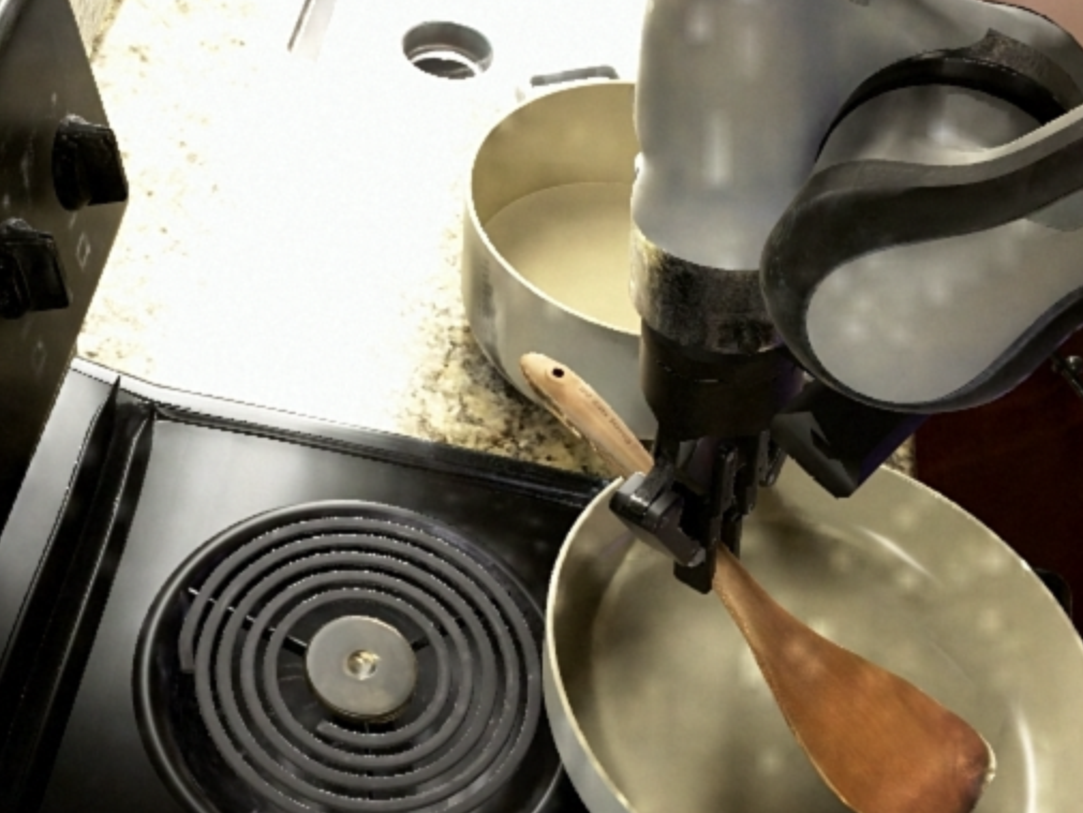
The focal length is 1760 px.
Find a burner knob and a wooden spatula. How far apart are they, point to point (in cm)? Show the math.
Burner knob: at (28, 269), depth ≈ 75.7 cm
Wooden spatula: at (888, 738), depth ≈ 87.6 cm
Gap across the image ≈ 46.4 cm
Depth gap = 87.6 − 75.7 = 11.9 cm
Distance = √(gap across the image² + depth gap²) = √(46.4² + 11.9²) = 47.9 cm
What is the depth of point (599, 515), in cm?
91.8
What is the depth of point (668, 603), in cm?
94.1
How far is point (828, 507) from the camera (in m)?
0.979
